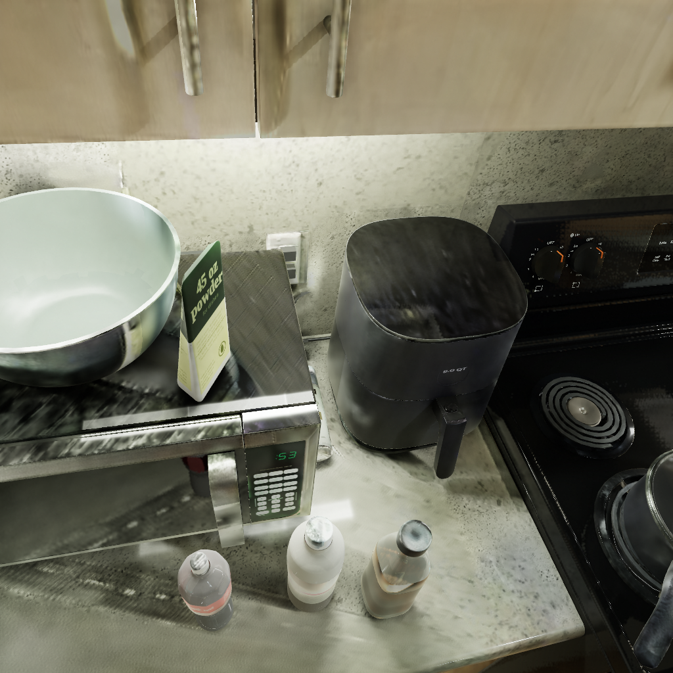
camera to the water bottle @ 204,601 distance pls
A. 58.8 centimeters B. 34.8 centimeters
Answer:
A.
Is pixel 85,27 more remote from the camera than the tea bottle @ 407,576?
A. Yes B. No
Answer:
B.
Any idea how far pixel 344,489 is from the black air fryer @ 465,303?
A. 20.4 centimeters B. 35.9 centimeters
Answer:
B.
